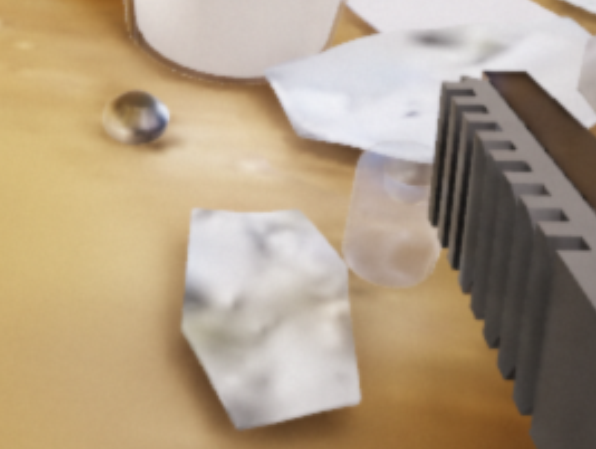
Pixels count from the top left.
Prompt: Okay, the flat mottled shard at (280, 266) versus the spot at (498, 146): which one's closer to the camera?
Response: The spot at (498, 146).

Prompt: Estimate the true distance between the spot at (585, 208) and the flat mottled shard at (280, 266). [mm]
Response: 188 mm.

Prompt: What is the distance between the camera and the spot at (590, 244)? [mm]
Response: 69 mm.

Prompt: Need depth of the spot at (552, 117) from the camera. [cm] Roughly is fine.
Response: 9 cm.

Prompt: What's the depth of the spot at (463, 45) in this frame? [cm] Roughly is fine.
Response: 34 cm.

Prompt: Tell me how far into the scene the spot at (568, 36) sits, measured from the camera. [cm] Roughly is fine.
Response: 34 cm.

